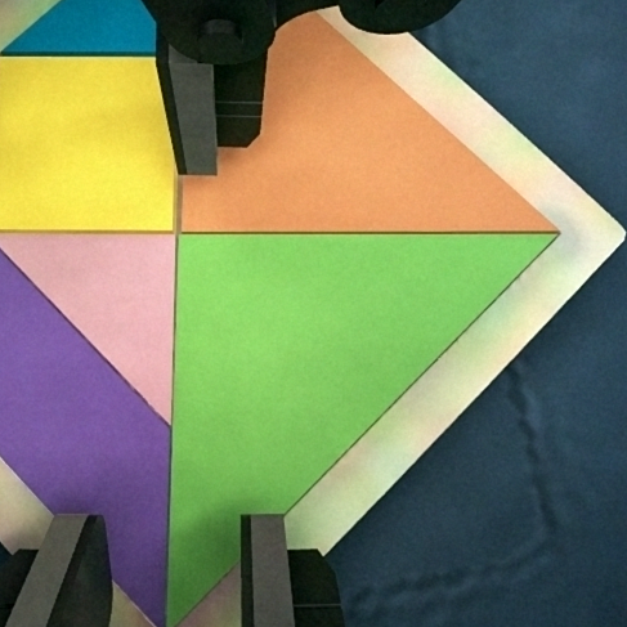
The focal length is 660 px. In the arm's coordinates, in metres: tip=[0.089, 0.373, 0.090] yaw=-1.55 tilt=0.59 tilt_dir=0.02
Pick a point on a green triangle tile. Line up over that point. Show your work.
Green triangle tile: at (285, 318)
Where the gripper would land: (178, 573)
Error right in the image ≈ 0.019 m
Error up in the image ≈ 0.045 m
Image right, in the arm's axes = (cos(yaw), sin(yaw)) = (cos(-1.55), sin(-1.55)) = (0.021, -1.000)
Image up, in the arm's axes = (-sin(yaw), cos(yaw)) = (1.000, 0.021)
Move = error right × image right + error up × image up = 0.019 × (0.021, -1.000) + 0.045 × (1.000, 0.021) = (0.045, -0.018) m
New position = tip + move = (0.089, 0.373) + (0.045, -0.018) = (0.134, 0.355) m
Length of the move = √(0.045² + (-0.018)²) = 0.048 m
Already lined up (within 0.02 m)? 0.048 ≥ 0.02, so no
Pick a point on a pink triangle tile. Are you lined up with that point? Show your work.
Pink triangle tile: at (139, 308)
Where the gripper would land: (178, 573)
Error right in the image ≈ -0.008 m
Error up in the image ≈ 0.046 m
Image right, in the arm's axes = (cos(yaw), sin(yaw)) = (cos(-1.55), sin(-1.55)) = (0.021, -1.000)
Image up, in the arm's axes = (-sin(yaw), cos(yaw)) = (1.000, 0.021)
Move = error right × image right + error up × image up = -0.008 × (0.021, -1.000) + 0.046 × (1.000, 0.021) = (0.046, 0.009) m
New position = tip + move = (0.089, 0.373) + (0.046, 0.009) = (0.135, 0.382) m
Length of the move = √(0.046² + 0.009²) = 0.047 m
Lined up (within 0.02 m)? 0.047 ≥ 0.02, so no
